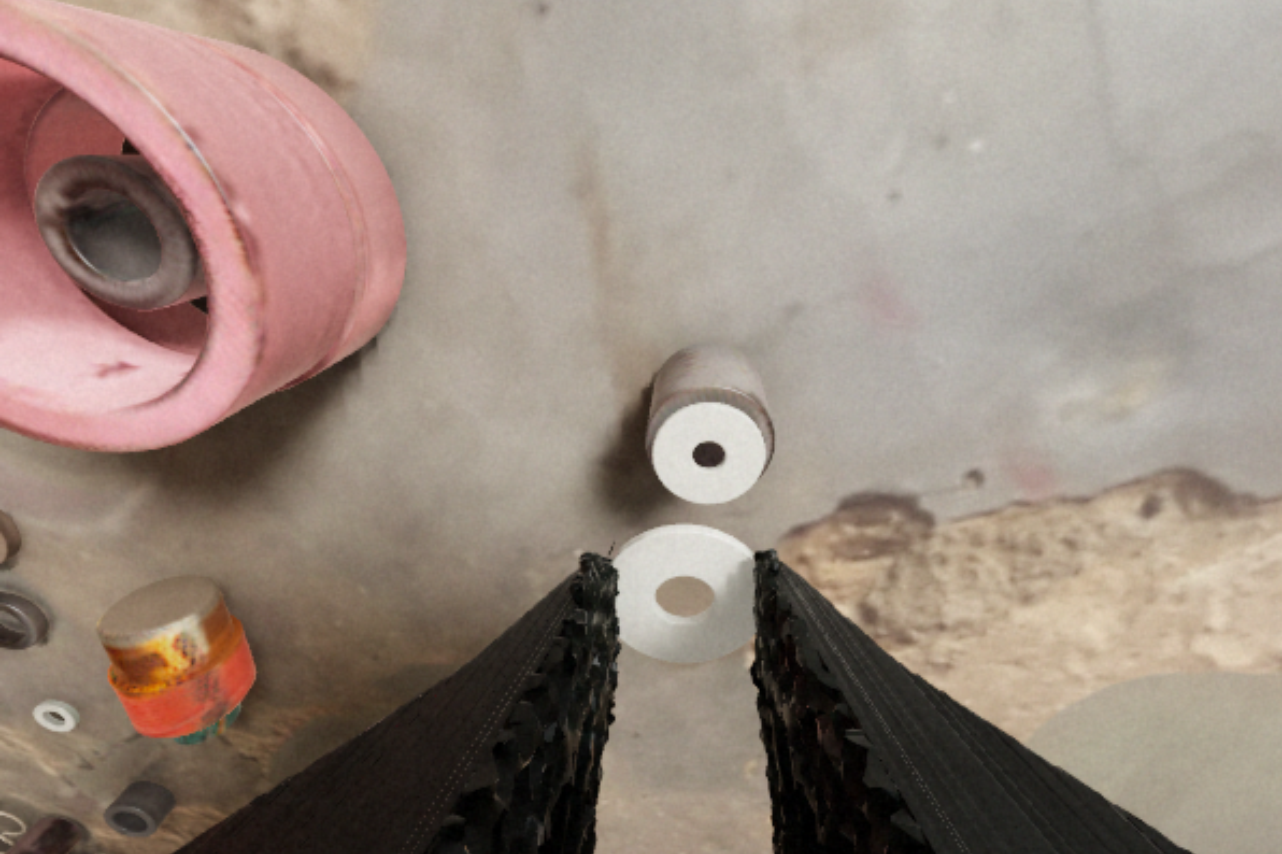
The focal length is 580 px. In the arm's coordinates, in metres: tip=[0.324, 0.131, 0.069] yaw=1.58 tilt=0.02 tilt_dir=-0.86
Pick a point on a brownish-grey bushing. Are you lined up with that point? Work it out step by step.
Brownish-grey bushing: pixel (680, 388)
Going straight down, the gripper lands at: (687, 471)
Gap right in the picture ≈ -0.001 m
Gap up in the picture ≈ 0.018 m
Picture right, in the arm's axes = (cos(yaw), sin(yaw)) = (cos(1.58), sin(1.58)) = (-0.009, 1.000)
Picture up, in the arm's axes = (-sin(yaw), cos(yaw)) = (-1.000, -0.009)
Move = gap right × picture right + gap up × picture up = -0.001 × (-0.009, 1.000) + 0.018 × (-1.000, -0.009) = (-0.018, -0.001) m
Goal = tip + move = (0.324, 0.131) + (-0.018, -0.001) = (0.306, 0.130) m
Length of the move = √((-0.018)² + (-0.001)²) = 0.018 m
Lined up (within 0.02 m)? 0.018 < 0.02, so yes
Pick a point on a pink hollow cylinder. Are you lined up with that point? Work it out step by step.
Pink hollow cylinder: pixel (198, 145)
Going straight down, the gripper lands at: (687, 471)
Gap right in the picture ≈ -0.068 m
Gap up in the picture ≈ 0.064 m
Picture right, in the arm's axes = (cos(yaw), sin(yaw)) = (cos(1.58), sin(1.58)) = (-0.009, 1.000)
Picture up, in the arm's axes = (-sin(yaw), cos(yaw)) = (-1.000, -0.009)
Move = gap right × picture right + gap up × picture up = -0.068 × (-0.009, 1.000) + 0.064 × (-1.000, -0.009) = (-0.063, -0.069) m
Goal = tip + move = (0.324, 0.131) + (-0.063, -0.069) = (0.261, 0.062) m
Length of the move = √((-0.063)² + (-0.069)²) = 0.093 m
Lined up (within 0.02 m)? 0.093 ≥ 0.02, so no
